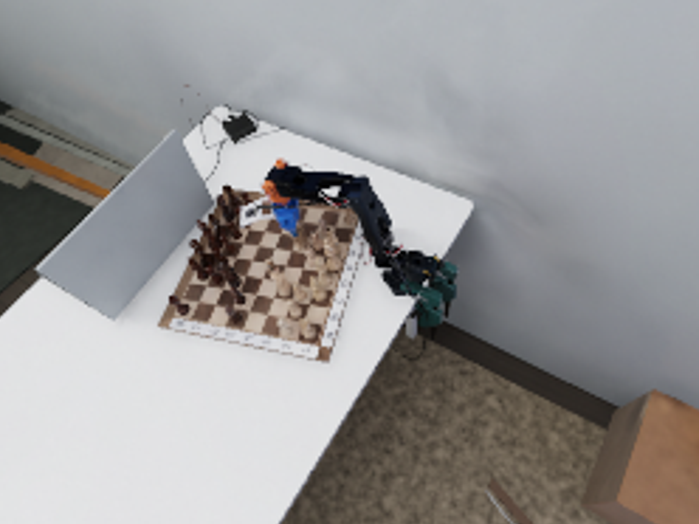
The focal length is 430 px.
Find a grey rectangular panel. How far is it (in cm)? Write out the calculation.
Location: (108, 260)
Endpoints: (73, 295), (197, 171)
Apparent span = √((197 − 73)² + (295 − 171)²) = 175 px
Actual span ≈ 35.0 cm
Depth = focal length × actual span / apparent span = 430 × 35.0 / 175 = 86.0 cm
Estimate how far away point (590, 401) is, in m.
1.436
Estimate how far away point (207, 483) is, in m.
0.758
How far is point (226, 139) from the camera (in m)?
1.160
